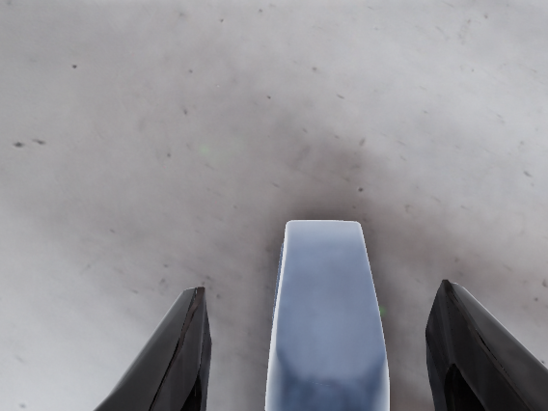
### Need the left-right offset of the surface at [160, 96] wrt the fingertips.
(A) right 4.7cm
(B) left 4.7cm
(B)

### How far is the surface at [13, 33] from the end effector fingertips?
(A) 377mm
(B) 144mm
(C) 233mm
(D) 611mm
(B)

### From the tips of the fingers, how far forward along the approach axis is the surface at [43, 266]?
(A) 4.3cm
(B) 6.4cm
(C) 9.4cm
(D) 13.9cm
(A)

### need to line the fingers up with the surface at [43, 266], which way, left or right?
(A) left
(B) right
(A)

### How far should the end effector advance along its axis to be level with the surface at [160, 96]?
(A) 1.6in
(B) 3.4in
(B)

